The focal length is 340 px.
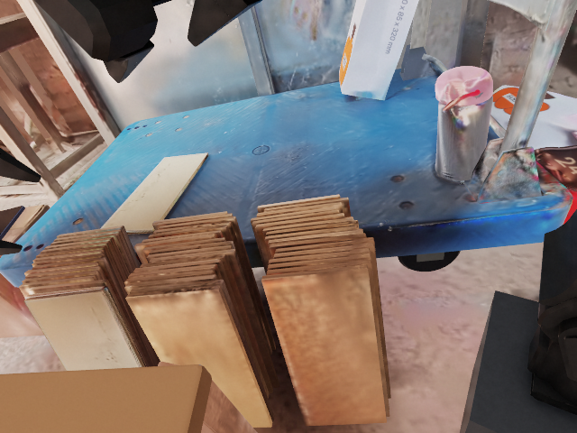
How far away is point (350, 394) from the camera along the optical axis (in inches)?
16.78

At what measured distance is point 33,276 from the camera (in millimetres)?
451

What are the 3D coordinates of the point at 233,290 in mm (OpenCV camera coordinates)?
(-67, 89, 414)

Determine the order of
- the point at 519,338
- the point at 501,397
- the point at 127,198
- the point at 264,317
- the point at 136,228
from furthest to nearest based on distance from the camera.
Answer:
the point at 127,198 → the point at 136,228 → the point at 264,317 → the point at 519,338 → the point at 501,397

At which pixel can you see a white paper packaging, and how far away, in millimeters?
(381, 41), 690 millimeters

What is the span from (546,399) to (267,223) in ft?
1.013

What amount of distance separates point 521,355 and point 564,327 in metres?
0.121

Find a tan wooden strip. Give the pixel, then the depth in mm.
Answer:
(294, 202), 442 mm

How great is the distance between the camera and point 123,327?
434 mm

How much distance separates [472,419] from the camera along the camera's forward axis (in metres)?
0.278

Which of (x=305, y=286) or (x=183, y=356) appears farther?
(x=183, y=356)

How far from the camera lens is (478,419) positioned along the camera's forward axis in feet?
0.909

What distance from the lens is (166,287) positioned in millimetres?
374

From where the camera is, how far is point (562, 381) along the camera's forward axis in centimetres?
26.2

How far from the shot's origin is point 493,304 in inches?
13.74

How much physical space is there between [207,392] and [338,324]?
0.598ft

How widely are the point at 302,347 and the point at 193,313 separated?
130 millimetres

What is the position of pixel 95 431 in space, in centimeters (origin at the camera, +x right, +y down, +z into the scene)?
(-11.8, 13.1, 20.8)

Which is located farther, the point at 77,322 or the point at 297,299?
the point at 77,322
